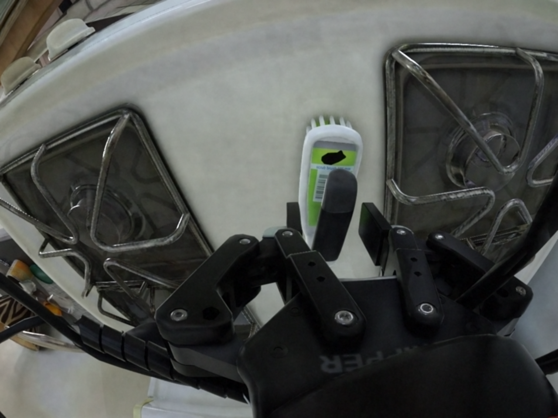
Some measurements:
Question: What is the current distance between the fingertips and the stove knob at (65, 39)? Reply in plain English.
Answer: 276 mm in a straight line.

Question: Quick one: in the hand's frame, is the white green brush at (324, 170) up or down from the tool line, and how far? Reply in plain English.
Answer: It's 22 mm up.

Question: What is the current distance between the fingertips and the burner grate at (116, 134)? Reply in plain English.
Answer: 149 mm in a straight line.

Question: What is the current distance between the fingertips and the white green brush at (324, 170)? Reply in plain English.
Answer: 33 mm in a straight line.

